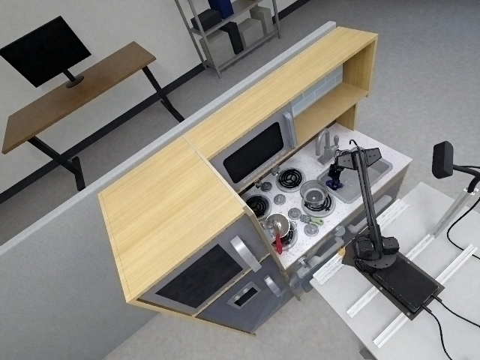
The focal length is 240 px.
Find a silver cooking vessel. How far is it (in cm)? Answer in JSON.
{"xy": [285, 225], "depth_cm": 92.9}
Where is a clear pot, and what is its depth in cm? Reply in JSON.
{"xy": [311, 192], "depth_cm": 98.7}
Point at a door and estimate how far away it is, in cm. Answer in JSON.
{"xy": [192, 284], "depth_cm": 58.8}
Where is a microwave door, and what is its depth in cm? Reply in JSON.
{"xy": [261, 142], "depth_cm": 76.3}
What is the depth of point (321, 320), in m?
1.24
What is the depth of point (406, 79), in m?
2.06
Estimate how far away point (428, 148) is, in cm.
162.5
